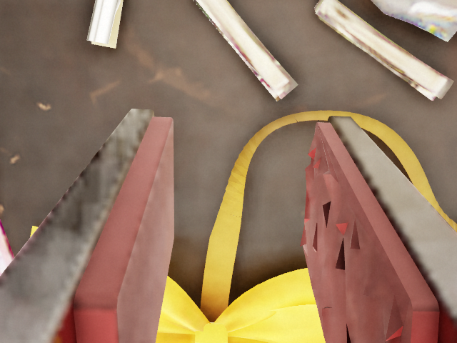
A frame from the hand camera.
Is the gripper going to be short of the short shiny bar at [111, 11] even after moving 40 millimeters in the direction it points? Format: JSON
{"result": true}
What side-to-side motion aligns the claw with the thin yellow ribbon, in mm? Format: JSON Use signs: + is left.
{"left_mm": 2}
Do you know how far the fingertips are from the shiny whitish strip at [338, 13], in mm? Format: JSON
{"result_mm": 89}
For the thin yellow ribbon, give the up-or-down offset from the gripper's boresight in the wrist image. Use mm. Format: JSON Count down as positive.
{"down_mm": 53}
